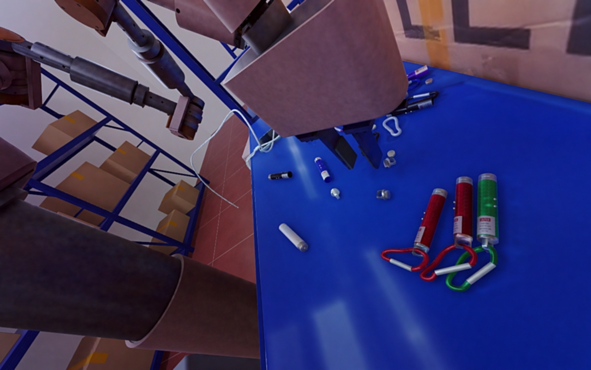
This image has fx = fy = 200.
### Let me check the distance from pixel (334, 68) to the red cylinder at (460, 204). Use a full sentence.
The Euclidean distance from pixel (334, 68) to the red cylinder at (460, 204) measures 16.5 centimeters.

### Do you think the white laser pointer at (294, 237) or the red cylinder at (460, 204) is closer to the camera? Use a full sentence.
In this photo, of the white laser pointer at (294, 237) and the red cylinder at (460, 204), the one closer to the camera is the red cylinder.

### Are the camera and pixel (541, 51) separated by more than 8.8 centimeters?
Yes

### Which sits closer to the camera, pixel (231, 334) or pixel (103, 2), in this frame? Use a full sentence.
Comparing how far pixel (231, 334) and pixel (103, 2) are from the camera, the nearer is pixel (103, 2).

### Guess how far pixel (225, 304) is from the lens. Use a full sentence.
By my estimate, pixel (225, 304) is 45.6 centimeters from the camera.

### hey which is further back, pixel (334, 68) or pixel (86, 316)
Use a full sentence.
Seen from the camera, of pixel (334, 68) and pixel (86, 316) the further one is pixel (86, 316).

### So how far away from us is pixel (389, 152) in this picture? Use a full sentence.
Seen from the camera, pixel (389, 152) lies at a depth of 28.0 centimeters.

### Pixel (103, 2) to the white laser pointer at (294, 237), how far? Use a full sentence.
The segment joining pixel (103, 2) and the white laser pointer at (294, 237) has a length of 43.5 centimeters.

